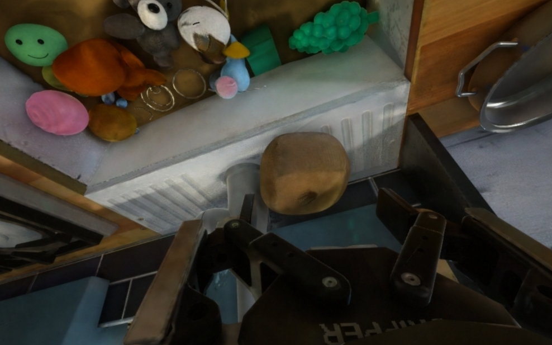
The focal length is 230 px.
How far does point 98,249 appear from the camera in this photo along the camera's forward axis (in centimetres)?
33.6

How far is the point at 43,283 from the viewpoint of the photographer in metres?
0.346

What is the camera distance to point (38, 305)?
28.4 centimetres

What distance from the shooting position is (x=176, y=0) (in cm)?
17.3

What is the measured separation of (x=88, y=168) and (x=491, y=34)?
37.6cm

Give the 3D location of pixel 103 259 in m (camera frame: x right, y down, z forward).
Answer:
(-0.253, 0.128, 0.334)

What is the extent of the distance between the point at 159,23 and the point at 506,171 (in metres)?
0.307

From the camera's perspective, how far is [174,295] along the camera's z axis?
0.069 meters

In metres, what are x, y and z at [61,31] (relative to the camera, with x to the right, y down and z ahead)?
(-0.183, -0.120, 0.196)

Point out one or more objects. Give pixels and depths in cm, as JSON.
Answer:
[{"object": "orange toy", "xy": [102, 65], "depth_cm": 17.7}, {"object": "green block", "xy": [260, 41], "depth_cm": 21.1}, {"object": "brownish-yellow oval toy", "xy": [112, 120], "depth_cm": 23.8}, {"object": "grey plush bear", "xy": [152, 36], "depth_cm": 18.3}, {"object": "green toy grapes", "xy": [337, 32], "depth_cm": 20.9}]

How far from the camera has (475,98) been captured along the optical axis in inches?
7.01

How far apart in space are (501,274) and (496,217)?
26mm

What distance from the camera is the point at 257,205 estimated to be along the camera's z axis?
20.4cm

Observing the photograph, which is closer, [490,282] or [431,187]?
[490,282]

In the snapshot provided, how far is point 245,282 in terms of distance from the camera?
10.7cm

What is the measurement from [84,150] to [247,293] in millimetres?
238

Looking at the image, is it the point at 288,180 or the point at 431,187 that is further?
the point at 431,187

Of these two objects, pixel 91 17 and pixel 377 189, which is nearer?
pixel 91 17
